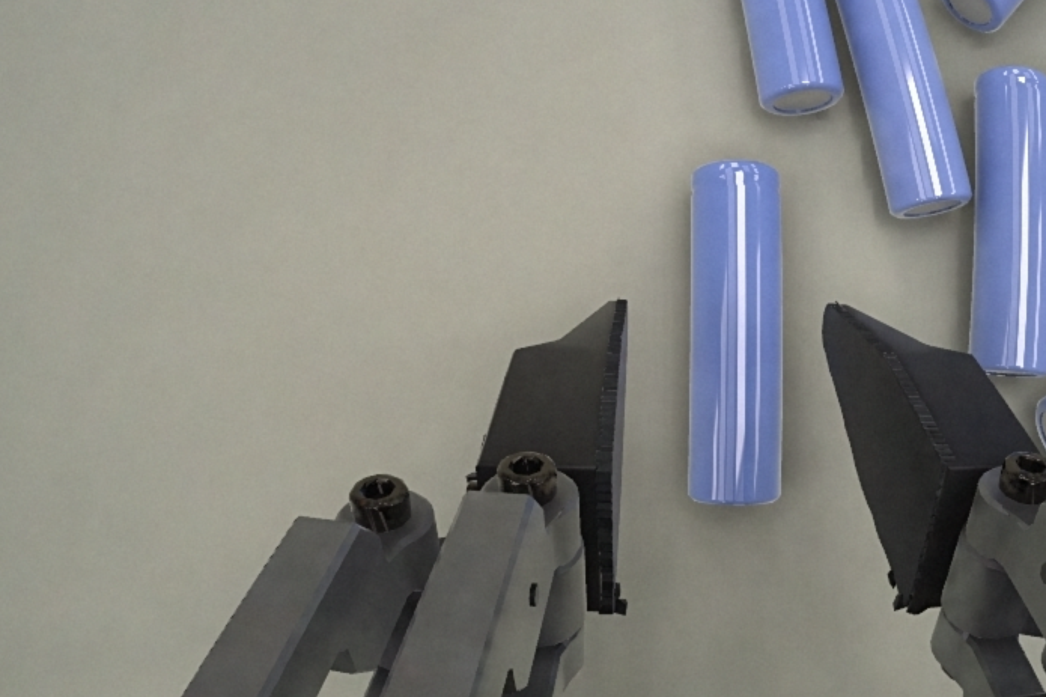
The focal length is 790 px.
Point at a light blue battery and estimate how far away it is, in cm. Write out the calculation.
Location: (735, 395)
Opposite edges: (734, 505), (738, 159)
Size in pixels = sqrt((738 - 734)^2 + (505 - 159)^2) = 346 px
True size: about 6.5 cm
Depth = focal length * true size / size in pixels = 790 * 6.5 / 346 = 14.8 cm
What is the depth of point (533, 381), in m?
0.092
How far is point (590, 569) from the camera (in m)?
0.082
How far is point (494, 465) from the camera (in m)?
0.077
